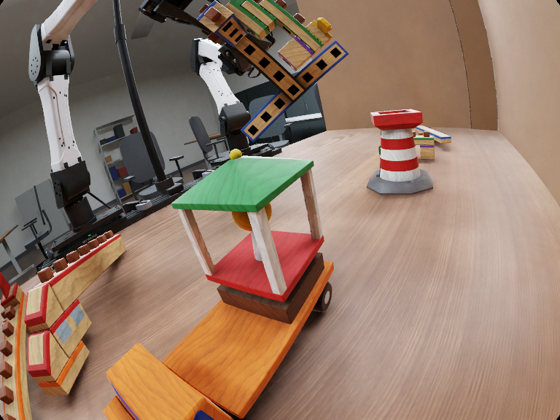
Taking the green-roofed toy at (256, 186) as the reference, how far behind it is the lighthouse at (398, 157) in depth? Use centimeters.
21.0cm
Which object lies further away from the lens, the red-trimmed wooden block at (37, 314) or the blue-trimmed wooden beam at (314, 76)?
the blue-trimmed wooden beam
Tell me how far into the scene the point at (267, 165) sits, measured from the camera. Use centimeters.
12.4cm
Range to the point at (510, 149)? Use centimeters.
39.1cm
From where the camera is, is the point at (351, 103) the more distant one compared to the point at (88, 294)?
yes
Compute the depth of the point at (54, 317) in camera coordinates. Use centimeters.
12.6cm
